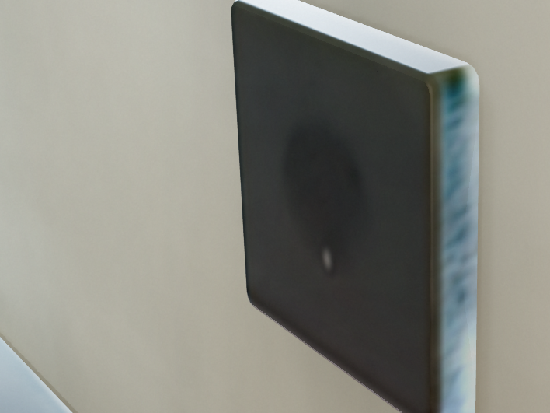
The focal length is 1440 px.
Pixel (343,131) appears at a camera distance of 331 millimetres.
The black wall socket seen at (403,320) appears at a camera distance of 328 millimetres.
Pixel (440,151) appears at a camera distance of 302 millimetres.
Pixel (459,320) appears at a camera distance of 321 millimetres.
Pixel (421,104) appears at a camera distance of 301 millimetres.
Pixel (273,49) appears at a camera distance of 350 millimetres.
Along the camera's viewing axis, pixel (254,120) is 367 millimetres out.
The depth of pixel (384,225) is 325 millimetres.
